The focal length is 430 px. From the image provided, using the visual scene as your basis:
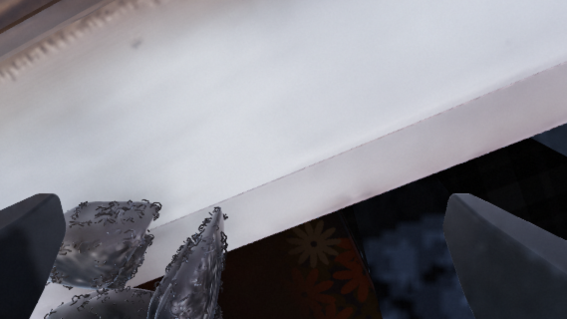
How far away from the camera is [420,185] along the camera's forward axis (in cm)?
69.0

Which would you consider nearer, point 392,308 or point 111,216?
point 111,216

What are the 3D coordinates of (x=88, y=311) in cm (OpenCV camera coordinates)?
(-7.9, 6.1, 17.2)

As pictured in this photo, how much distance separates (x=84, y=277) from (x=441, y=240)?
0.47 metres

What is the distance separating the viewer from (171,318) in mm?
150

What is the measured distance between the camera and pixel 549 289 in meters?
0.07

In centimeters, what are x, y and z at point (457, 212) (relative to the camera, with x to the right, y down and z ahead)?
(3.6, 1.1, 9.3)

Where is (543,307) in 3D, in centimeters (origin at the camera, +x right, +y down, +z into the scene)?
(4.0, 2.3, 6.9)

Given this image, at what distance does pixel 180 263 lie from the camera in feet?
0.54

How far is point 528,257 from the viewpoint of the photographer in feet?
0.23

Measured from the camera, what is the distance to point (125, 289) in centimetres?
18.8

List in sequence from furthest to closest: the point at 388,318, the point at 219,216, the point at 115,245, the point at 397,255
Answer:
the point at 397,255 > the point at 388,318 > the point at 219,216 > the point at 115,245

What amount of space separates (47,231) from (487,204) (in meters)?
0.09

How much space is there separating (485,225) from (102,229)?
0.12 meters

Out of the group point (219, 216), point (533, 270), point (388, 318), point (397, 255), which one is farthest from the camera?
point (397, 255)

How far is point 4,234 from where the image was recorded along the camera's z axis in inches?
2.96

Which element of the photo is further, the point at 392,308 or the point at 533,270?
the point at 392,308

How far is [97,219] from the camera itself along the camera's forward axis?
0.16 m

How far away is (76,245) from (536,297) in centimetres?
13.5

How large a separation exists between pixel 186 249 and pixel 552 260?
0.429 feet

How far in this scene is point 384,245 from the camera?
1.909ft

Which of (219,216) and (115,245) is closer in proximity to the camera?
(115,245)
